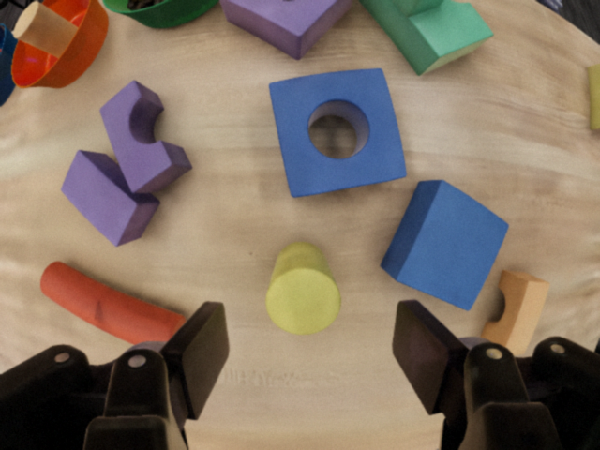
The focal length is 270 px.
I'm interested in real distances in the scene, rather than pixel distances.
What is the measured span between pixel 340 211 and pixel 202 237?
10.9 cm

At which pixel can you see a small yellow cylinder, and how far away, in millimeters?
(301, 274), 131 millimeters

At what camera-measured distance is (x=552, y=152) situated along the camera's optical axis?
0.646 feet

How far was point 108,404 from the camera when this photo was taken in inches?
1.21

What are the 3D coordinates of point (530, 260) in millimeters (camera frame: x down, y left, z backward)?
(36, -238, -211)

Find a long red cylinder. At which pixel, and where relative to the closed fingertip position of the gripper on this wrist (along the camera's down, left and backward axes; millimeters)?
(97, 303), offset (30, 174, -83)

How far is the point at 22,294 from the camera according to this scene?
8.39 inches

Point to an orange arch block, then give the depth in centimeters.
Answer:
(512,328), 17.9 centimeters

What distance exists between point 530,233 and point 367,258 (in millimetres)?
181

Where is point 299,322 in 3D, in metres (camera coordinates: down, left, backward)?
(0.050, 0.000, -0.135)

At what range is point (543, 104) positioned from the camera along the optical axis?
190 mm

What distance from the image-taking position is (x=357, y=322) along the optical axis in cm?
21.5

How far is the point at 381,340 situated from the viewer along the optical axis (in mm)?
218

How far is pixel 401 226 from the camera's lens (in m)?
0.198

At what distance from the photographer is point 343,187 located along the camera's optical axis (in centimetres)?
16.3

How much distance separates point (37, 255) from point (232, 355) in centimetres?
25.0

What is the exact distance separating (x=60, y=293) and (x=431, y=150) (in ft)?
1.129

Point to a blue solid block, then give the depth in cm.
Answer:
(438, 238), 16.8 cm

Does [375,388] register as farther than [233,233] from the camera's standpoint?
Yes

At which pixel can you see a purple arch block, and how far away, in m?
(134, 106), 0.155 m

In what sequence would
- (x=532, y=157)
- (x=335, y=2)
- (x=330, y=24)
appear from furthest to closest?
(x=532, y=157) → (x=330, y=24) → (x=335, y=2)

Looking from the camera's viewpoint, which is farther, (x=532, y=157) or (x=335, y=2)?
(x=532, y=157)
